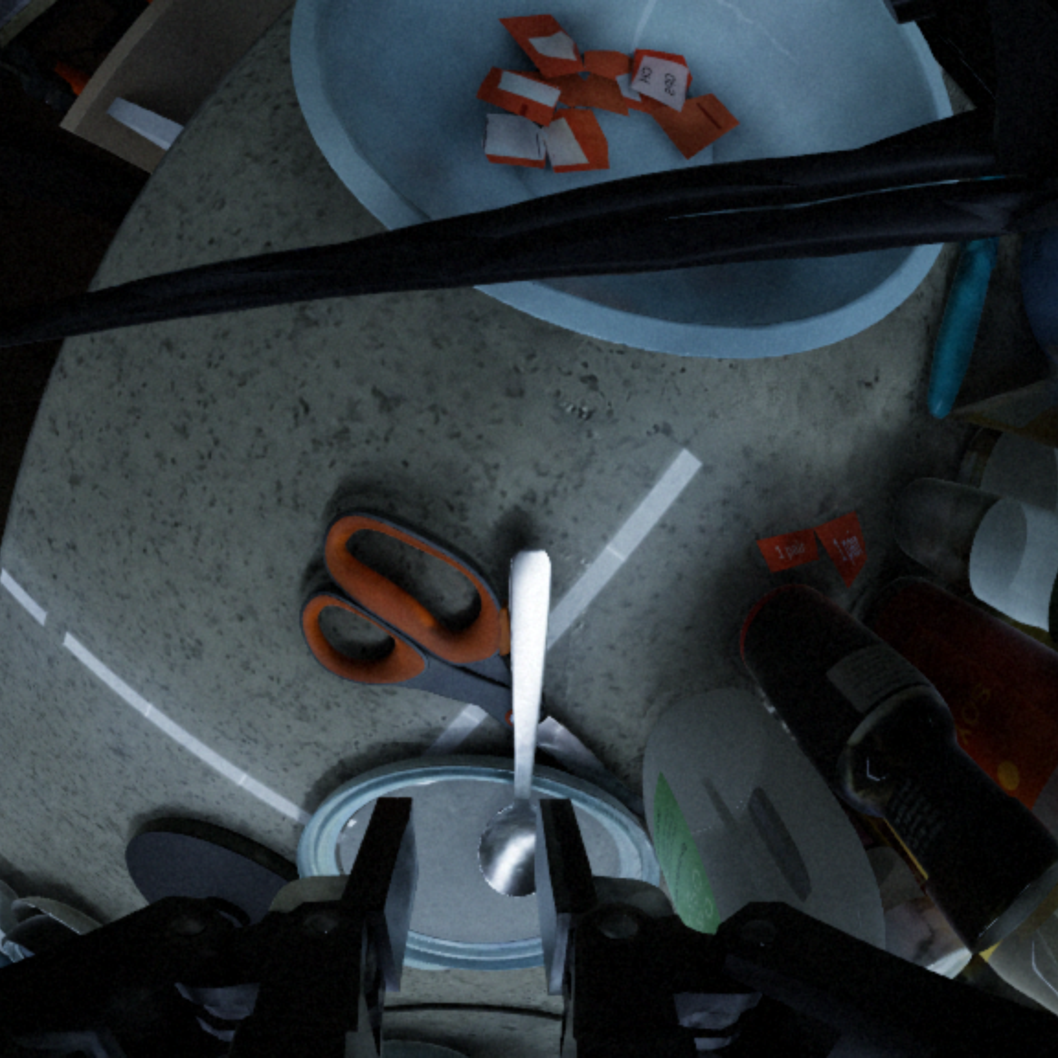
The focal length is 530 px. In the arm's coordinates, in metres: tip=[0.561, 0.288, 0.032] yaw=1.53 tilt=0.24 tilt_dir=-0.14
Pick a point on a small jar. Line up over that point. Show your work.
Small jar: at (990, 557)
Spot straight below the gripper: (485, 638)
Gap right in the image ≈ 0.178 m
Gap up in the image ≈ 0.047 m
Image right, in the arm's axes = (cos(yaw), sin(yaw)) = (cos(1.53), sin(1.53)) = (0.041, 0.999)
Image up, in the arm's axes = (-sin(yaw), cos(yaw)) = (-0.999, 0.041)
Move = gap right × image right + gap up × image up = 0.178 × (0.041, 0.999) + 0.047 × (-0.999, 0.041) = (-0.040, 0.180) m
Goal = tip + move = (0.561, 0.288) + (-0.040, 0.180) = (0.521, 0.468) m
Length of the move = √((-0.040)² + 0.180²) = 0.184 m
Lined up already (within 0.02 m)? 0.184 ≥ 0.02, so no
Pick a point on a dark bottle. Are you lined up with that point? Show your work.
Dark bottle: at (812, 675)
Spot straight below the gripper: (485, 638)
Gap right in the image ≈ 0.108 m
Gap up in the image ≈ 0.005 m, ignoring height (the point only appears below the landing spot because of the viewpoint)
Image right, in the arm's axes = (cos(yaw), sin(yaw)) = (cos(1.53), sin(1.53)) = (0.041, 0.999)
Image up, in the arm's axes = (-sin(yaw), cos(yaw)) = (-0.999, 0.041)
Move = gap right × image right + gap up × image up = 0.108 × (0.041, 0.999) + 0.005 × (-0.999, 0.041) = (-0.001, 0.108) m
Goal = tip + move = (0.561, 0.288) + (-0.001, 0.108) = (0.560, 0.396) m
Length of the move = √((-0.001)² + 0.108²) = 0.108 m
Lined up (within 0.02 m)? 0.108 ≥ 0.02, so no
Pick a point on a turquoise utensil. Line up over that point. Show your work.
Turquoise utensil: at (967, 318)
Spot straight below the gripper: (485, 638)
Gap right in the image ≈ 0.213 m
Gap up in the image ≈ 0.140 m
Image right, in the arm's axes = (cos(yaw), sin(yaw)) = (cos(1.53), sin(1.53)) = (0.041, 0.999)
Image up, in the arm's axes = (-sin(yaw), cos(yaw)) = (-0.999, 0.041)
Move = gap right × image right + gap up × image up = 0.213 × (0.041, 0.999) + 0.140 × (-0.999, 0.041) = (-0.131, 0.219) m
Goal = tip + move = (0.561, 0.288) + (-0.131, 0.219) = (0.430, 0.507) m
Length of the move = √((-0.131)² + 0.219²) = 0.255 m
Lined up already (within 0.02 m)? 0.255 ≥ 0.02, so no
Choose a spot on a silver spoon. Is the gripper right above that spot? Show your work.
Silver spoon: at (507, 867)
Spot straight below the gripper: (485, 638)
Gap right in the image ≈ 0.012 m
Gap up in the image ≈ -0.137 m
Image right, in the arm's axes = (cos(yaw), sin(yaw)) = (cos(1.53), sin(1.53)) = (0.041, 0.999)
Image up, in the arm's axes = (-sin(yaw), cos(yaw)) = (-0.999, 0.041)
Move = gap right × image right + gap up × image up = 0.012 × (0.041, 0.999) + (-0.137) × (-0.999, 0.041) = (0.137, 0.006) m
Goal = tip + move = (0.561, 0.288) + (0.137, 0.006) = (0.698, 0.294) m
Length of the move = √(0.137² + 0.006²) = 0.137 m
Lined up (within 0.02 m)? 0.137 ≥ 0.02, so no
